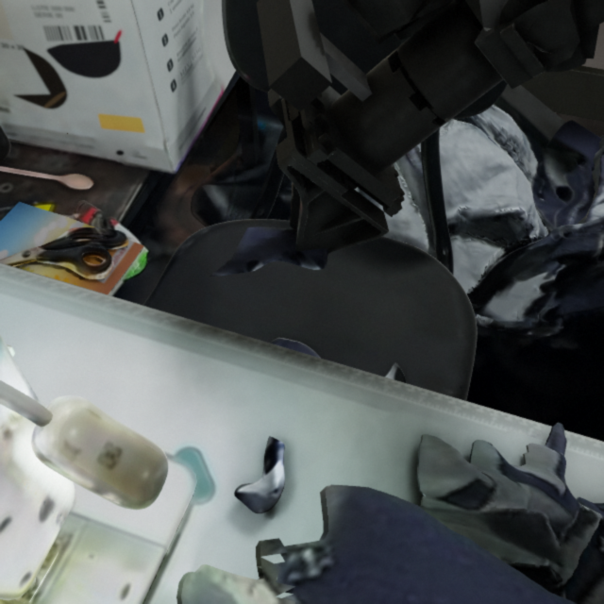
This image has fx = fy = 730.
Can you tell me whether the spot at <172, 297> or the dark blue scrap located at <255, 256> is closer to the camera?
the dark blue scrap located at <255, 256>
Depth-wise, how much farther is the spot at <568, 157> than the black handled scissors located at <61, 255>? A rough figure will do.
13in
From the camera, how far is the spot at <374, 69>? A rough figure will do.
18in
How far are the dark blue scrap located at <255, 256> and the black handled scissors located at <61, 255> from each other? A rough figure will do.
16in
How much distance separates the camera from the spot at <341, 314>? A rough figure will do.
36in
Does the spot at <601, 409> or the spot at <547, 125> sit farther from the camera?
the spot at <547, 125>
